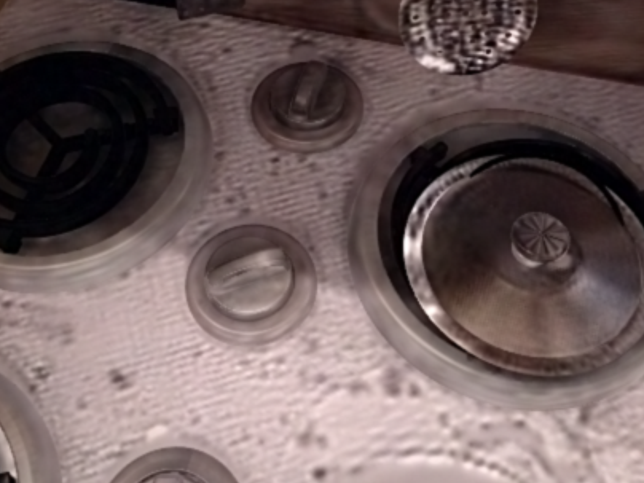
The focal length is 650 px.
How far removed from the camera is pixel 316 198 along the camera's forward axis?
0.945 feet

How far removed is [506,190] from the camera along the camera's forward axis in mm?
266

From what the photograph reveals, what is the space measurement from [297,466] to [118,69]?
7.73 inches

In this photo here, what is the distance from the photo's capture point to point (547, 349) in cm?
23.6

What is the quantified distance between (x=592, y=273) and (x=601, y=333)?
0.075ft

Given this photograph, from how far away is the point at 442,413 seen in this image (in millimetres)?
244

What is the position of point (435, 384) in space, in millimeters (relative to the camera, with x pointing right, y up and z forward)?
(43, -54, 249)

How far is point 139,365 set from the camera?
0.821 feet

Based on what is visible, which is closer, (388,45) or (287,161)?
(287,161)

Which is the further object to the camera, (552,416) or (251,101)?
(251,101)

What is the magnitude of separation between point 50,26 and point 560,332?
29.0 centimetres

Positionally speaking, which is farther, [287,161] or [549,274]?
[287,161]

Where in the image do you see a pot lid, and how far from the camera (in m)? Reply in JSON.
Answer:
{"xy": [506, 257], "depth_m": 0.249}

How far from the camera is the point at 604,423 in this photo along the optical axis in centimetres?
24.4

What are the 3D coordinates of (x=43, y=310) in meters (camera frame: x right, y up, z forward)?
(-0.114, -0.028, 0.261)

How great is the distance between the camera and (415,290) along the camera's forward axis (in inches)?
9.70

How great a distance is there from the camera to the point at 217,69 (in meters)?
0.324

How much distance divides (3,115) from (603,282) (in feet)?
0.851

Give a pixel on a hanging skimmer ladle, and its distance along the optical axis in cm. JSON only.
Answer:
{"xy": [475, 54], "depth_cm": 24.8}
